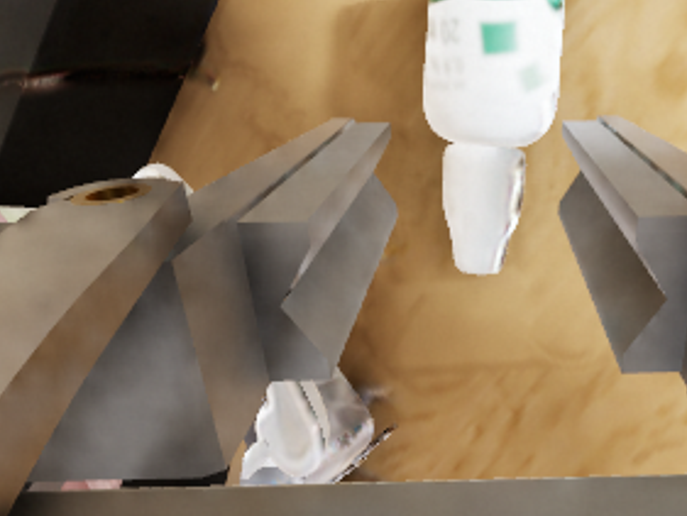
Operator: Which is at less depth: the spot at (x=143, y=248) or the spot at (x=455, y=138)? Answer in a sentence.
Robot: That's the spot at (x=143, y=248).
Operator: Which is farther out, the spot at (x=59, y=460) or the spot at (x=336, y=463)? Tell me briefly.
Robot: Probably the spot at (x=336, y=463).
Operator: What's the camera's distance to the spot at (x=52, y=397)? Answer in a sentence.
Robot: The camera is 3.1cm from the spot at (x=52, y=397).
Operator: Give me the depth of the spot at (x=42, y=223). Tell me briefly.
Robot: About 4.7cm from the camera.
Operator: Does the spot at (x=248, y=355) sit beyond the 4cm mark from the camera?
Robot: yes
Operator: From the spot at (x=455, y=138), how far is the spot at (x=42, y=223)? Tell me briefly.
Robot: Straight line: 8.3cm.
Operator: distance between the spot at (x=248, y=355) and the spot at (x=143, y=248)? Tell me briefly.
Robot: Close to 2.4cm.
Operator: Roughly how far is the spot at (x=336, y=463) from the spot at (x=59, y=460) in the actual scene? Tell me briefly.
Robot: roughly 8.2cm
